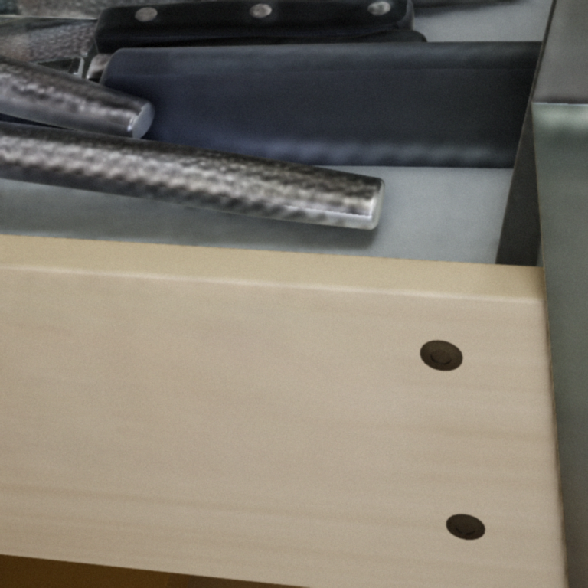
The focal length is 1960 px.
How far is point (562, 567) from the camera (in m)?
0.497
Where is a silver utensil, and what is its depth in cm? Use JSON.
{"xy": [191, 178], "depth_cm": 58.1}
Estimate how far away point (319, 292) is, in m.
0.446
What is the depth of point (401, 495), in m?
0.492
